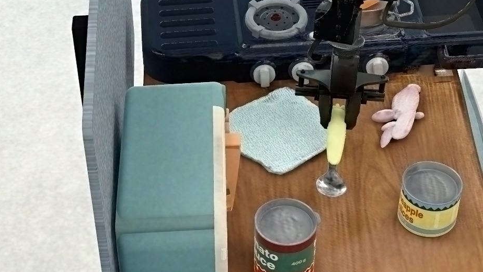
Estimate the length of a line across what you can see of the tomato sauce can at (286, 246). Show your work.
Actual size ~ 6.3 cm
Opposite edges: (254, 246), (315, 246)
Size in the image = 315 - 254 = 61 px
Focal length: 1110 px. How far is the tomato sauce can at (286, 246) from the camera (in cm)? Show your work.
Depth = focal length * actual size / size in the image = 1110 * 6.3 / 61 = 114.6 cm
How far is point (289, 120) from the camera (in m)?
1.366
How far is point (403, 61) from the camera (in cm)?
141.0
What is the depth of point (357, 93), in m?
1.263
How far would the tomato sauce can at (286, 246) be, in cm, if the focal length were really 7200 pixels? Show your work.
Depth = focal length * actual size / size in the image = 7200 * 6.3 / 61 = 743.6 cm
